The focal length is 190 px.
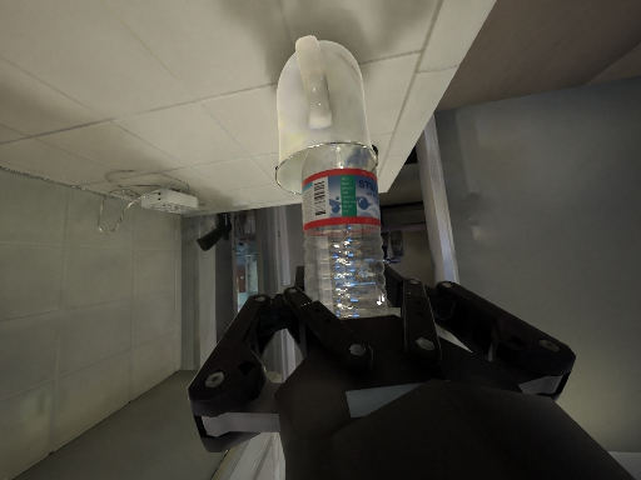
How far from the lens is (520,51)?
1.084 m

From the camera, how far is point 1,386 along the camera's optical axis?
10.54 inches

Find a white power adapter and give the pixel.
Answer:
(167, 198)

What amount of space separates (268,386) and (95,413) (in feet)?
1.862

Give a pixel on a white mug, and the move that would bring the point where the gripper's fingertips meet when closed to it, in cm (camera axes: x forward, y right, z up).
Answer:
(306, 78), offset (-7.2, -2.5, 11.1)

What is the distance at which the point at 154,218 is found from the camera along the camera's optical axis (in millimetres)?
506

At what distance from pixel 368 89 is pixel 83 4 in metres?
0.218

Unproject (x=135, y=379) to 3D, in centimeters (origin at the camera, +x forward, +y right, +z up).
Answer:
(42.8, -41.5, -31.4)

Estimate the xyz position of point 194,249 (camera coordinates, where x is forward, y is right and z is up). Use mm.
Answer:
(636, -420, -31)

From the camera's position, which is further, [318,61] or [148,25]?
[148,25]

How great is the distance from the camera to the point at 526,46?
1.060 metres

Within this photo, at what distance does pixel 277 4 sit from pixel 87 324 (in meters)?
0.569

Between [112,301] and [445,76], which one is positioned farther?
[112,301]

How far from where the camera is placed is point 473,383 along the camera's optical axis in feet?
0.206

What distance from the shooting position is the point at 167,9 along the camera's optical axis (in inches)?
5.02

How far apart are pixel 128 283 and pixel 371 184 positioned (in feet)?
1.880

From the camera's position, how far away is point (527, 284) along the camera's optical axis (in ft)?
4.223

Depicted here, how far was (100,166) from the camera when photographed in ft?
0.982

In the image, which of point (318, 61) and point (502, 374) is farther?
point (318, 61)
